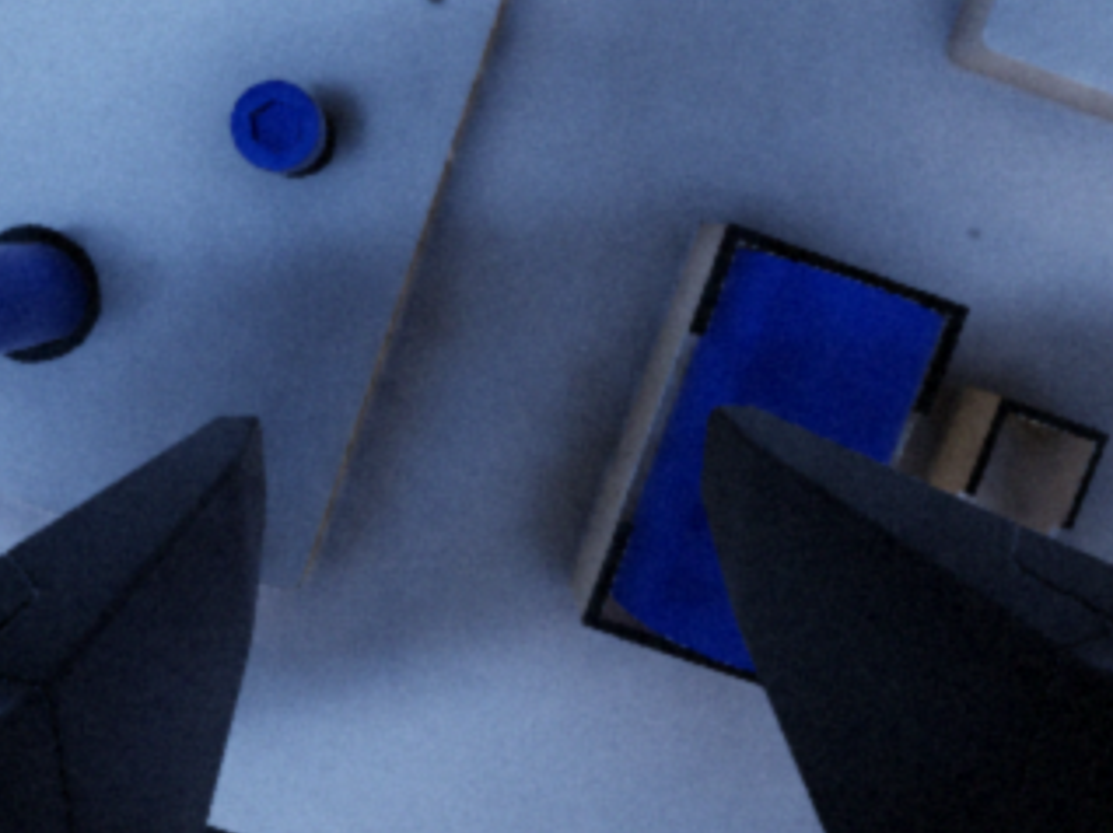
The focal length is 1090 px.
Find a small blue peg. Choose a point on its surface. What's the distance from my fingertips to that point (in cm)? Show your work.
Where the fingertips would meet: at (486, 461), depth ~ 11.0 cm
Small blue peg: at (285, 117), depth ~ 16.0 cm
Ahead = object depth - fingertip depth = 16.0 - 11.0 = 5.0 cm
Right of the fingertips ~ -2.8 cm
Down from the fingertips ~ -4.4 cm
Total distance = sqrt(ahead**2 + right**2 + down**2) = sqrt(5.0**2 + (-2.8)**2 + (-4.4)**2) = 7.2 cm
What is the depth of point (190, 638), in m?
0.080
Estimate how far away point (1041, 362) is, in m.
0.187
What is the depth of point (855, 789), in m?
0.082
